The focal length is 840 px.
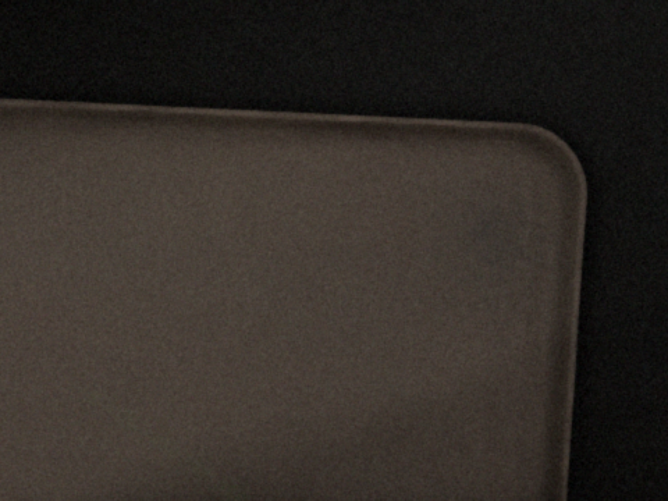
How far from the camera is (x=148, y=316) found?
41.6 centimetres

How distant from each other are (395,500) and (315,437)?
0.052m

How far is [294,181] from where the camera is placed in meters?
0.413

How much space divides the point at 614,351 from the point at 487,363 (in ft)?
0.214

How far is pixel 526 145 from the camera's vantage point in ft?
1.354

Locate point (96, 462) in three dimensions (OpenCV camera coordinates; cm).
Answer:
(-11.9, 10.7, 42.1)

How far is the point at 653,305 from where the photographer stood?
424 millimetres

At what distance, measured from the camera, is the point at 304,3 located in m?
0.410

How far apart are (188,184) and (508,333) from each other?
0.576 ft

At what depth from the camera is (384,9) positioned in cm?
41.1

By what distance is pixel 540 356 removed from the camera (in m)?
0.421

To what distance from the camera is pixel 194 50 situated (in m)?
0.411

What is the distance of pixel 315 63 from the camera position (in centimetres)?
41.2

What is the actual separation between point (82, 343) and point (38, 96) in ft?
0.405

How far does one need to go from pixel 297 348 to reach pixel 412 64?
5.98 inches

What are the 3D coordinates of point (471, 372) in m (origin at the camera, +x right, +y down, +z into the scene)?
(0.069, 0.061, 0.421)

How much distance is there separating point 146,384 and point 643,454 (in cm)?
25.5

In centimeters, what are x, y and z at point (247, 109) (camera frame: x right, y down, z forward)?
(-4.3, -7.0, 41.3)
